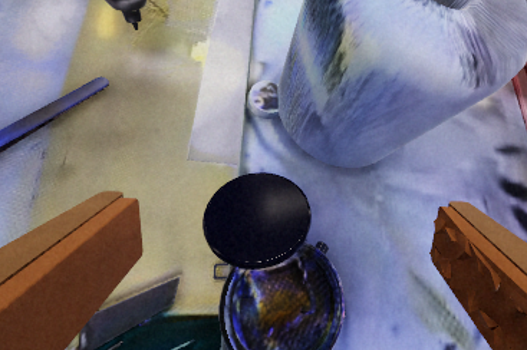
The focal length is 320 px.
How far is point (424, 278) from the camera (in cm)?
15.5
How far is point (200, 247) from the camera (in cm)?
19.8
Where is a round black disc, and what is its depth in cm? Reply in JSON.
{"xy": [240, 220], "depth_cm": 12.8}
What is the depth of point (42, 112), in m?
0.20
